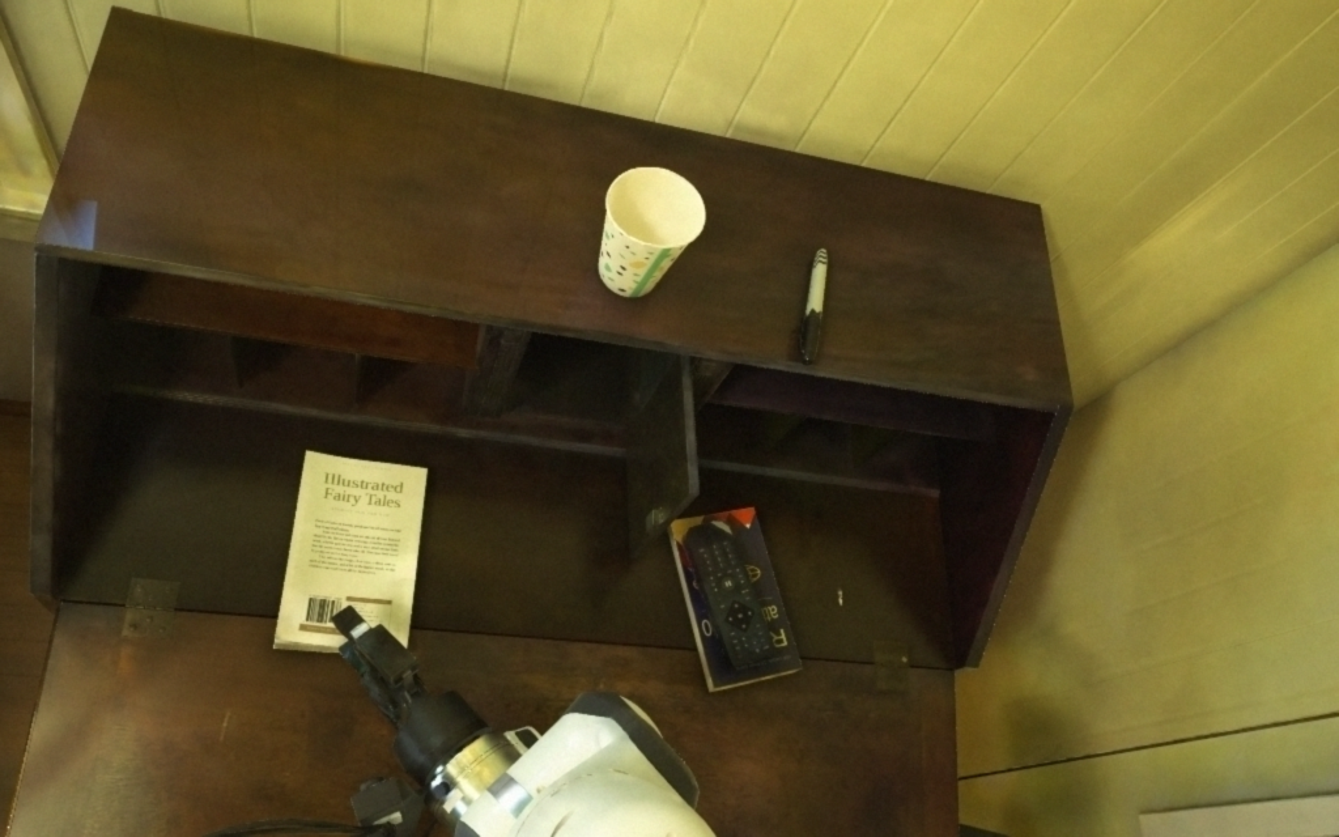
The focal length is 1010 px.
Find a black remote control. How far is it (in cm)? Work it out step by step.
Position in the image: (714, 581)
Edges: (702, 523), (752, 661)
Apparent size = √((752 − 702)² + (661 − 523)²) = 147 px
Real size ≈ 15.9 cm
Depth = focal length × real size ÷ apparent size = 1010 × 15.9 ÷ 147 = 109.2 cm
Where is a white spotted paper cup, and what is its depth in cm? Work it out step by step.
Position in the image: (659, 225)
Edges: (599, 273), (682, 177)
Apparent size = √((682 − 599)² + (273 − 177)²) = 127 px
Real size ≈ 12.2 cm
Depth = focal length × real size ÷ apparent size = 1010 × 12.2 ÷ 127 = 97.0 cm
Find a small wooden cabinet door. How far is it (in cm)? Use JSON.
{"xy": [658, 438], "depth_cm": 106.0}
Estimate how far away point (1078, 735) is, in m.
1.65
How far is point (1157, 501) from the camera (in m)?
1.55
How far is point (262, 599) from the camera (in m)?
1.01
